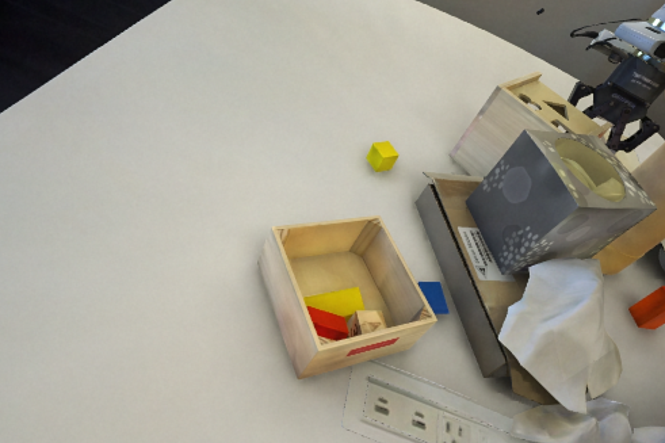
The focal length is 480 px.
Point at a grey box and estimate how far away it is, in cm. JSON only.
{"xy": [532, 187], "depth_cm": 51.3}
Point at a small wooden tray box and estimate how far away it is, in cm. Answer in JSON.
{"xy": [313, 249], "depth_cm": 53.0}
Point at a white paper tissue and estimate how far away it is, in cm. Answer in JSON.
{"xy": [566, 338], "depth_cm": 47.4}
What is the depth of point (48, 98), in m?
0.578
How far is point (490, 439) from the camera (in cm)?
46.1
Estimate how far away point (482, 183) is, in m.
0.585
